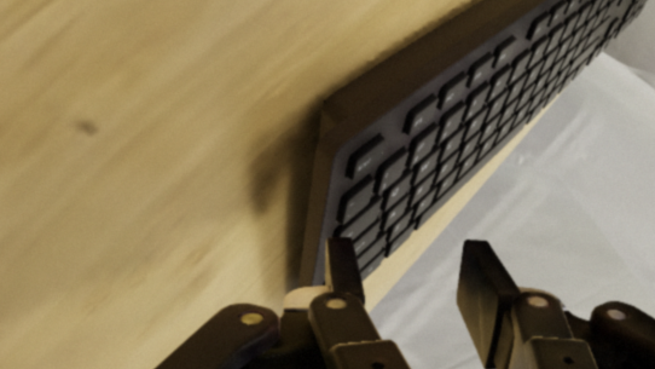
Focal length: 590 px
- point <470, 150> horizontal side vs hand: right
- left or right from the fingertips to point <444, 185>: right
- the black keyboard seen at <381, 189> vertical offset from gripper line, end-effector frame (centimetres): up by 1
- point <392, 56> forward distance from tips along the gripper's axis (centimetres): 5
- gripper advance to level with the black keyboard seen at <381, 189> (centimetres): 4
